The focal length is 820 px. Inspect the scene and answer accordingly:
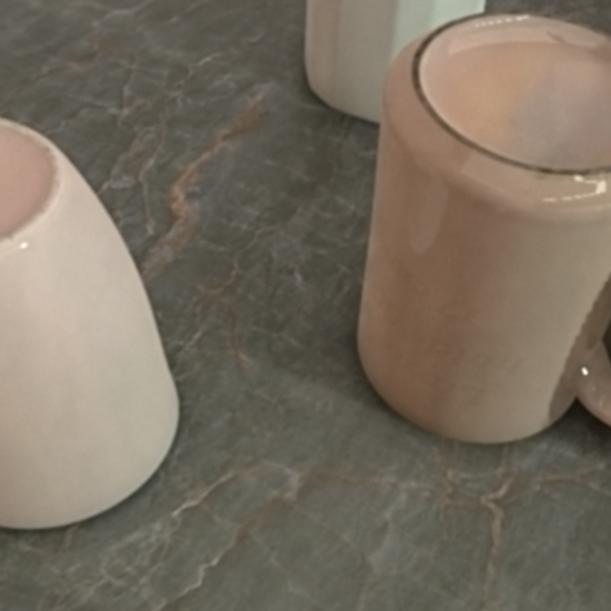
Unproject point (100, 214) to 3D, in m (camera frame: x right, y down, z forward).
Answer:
(-0.052, -0.022, 0.225)

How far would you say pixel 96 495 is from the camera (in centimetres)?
25.6

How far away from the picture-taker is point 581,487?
269 millimetres

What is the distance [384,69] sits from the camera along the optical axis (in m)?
0.376

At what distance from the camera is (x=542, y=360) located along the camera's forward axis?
0.246 meters

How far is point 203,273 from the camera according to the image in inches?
13.11

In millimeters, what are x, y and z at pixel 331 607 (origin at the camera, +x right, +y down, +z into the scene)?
(8, 93, 242)

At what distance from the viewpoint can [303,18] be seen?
1.489 ft

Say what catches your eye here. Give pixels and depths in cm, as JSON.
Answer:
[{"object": "beige pink mug", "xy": [517, 213], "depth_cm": 20.1}]

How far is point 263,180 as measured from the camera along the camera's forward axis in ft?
1.213

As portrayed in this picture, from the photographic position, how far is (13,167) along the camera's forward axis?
8.51 inches
